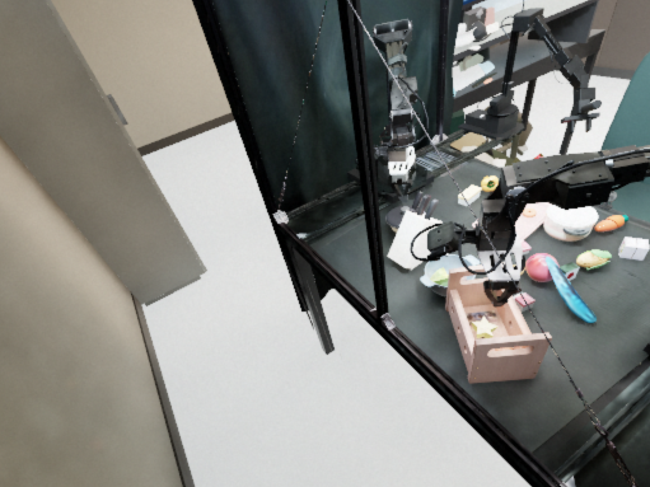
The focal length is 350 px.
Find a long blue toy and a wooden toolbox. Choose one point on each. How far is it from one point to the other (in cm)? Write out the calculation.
Long blue toy: pixel (574, 300), depth ≈ 75.9 cm
Wooden toolbox: pixel (532, 347), depth ≈ 62.1 cm
Difference in the image plane ≈ 18.9 cm
Depth difference = 75.9 − 62.1 = 13.8 cm
Distance = √(difference in the image plane² + depth difference²) = √(18.9² + 13.8²) = 23.4 cm
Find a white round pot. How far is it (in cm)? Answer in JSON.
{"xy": [555, 228], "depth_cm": 92.1}
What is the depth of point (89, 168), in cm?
167.4
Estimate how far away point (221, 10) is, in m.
0.844
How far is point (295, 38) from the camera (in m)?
0.956
